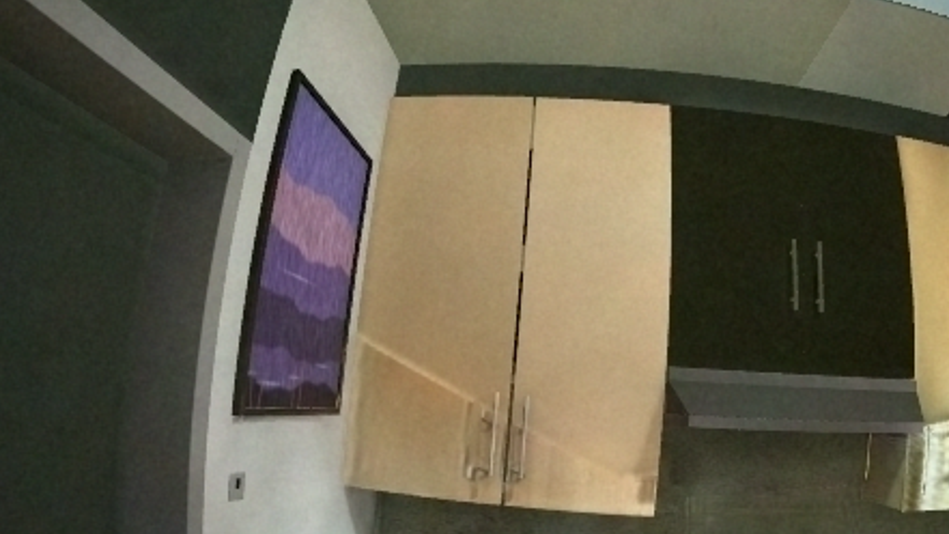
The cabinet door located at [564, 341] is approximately 0.40 m in width.
